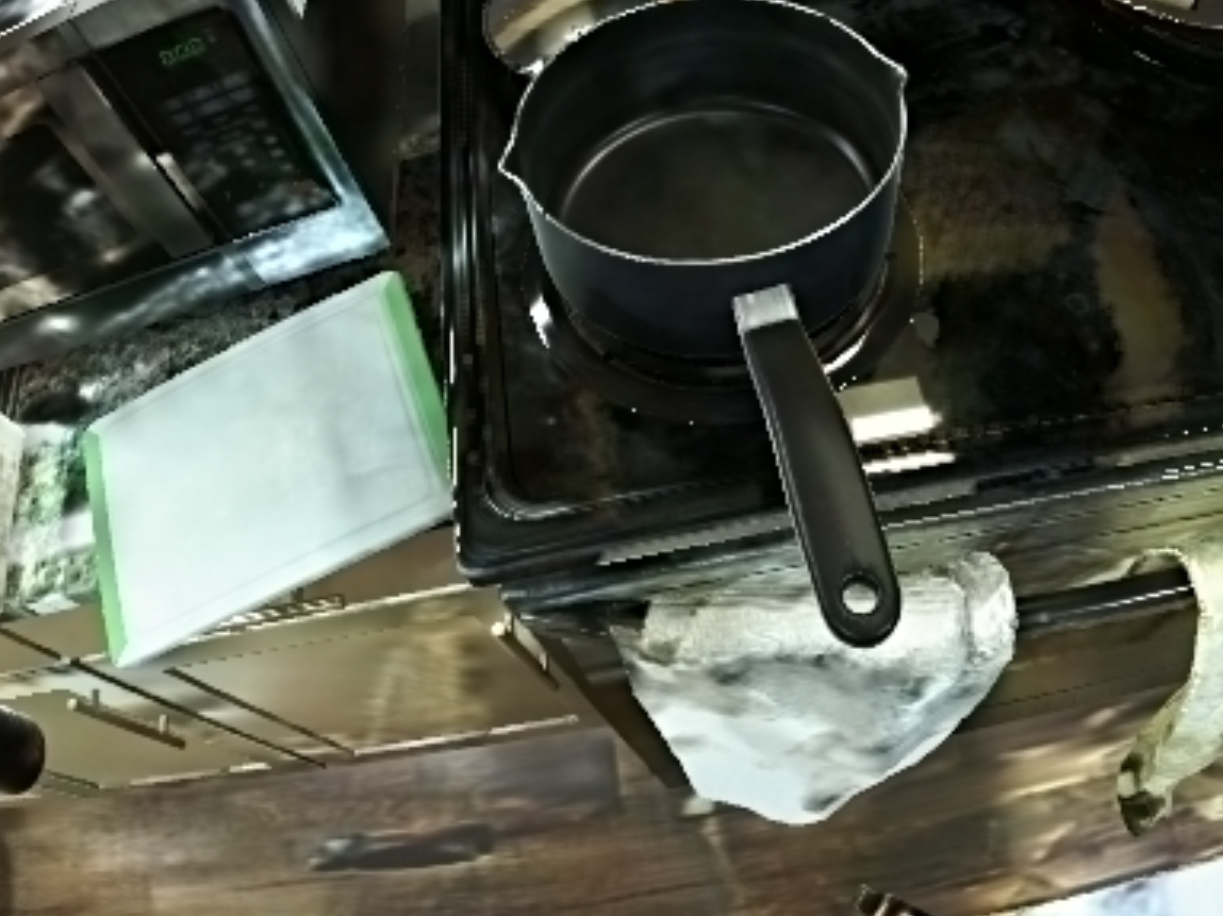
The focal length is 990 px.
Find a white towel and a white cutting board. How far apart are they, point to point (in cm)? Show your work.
White towel: pixel (774, 710), depth ≈ 60.4 cm
White cutting board: pixel (314, 464), depth ≈ 59.5 cm
Difference in the image plane ≈ 32.9 cm
Depth difference = 60.4 - 59.5 = 0.9 cm
Straight-line distance = sqrt(difference in the image plane^2 + depth difference^2) = sqrt(32.9^2 + 0.9^2) = 32.9 cm
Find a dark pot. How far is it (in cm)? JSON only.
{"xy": [761, 186], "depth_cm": 55.1}
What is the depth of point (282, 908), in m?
1.357
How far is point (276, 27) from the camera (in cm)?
44.3
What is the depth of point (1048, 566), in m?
0.636
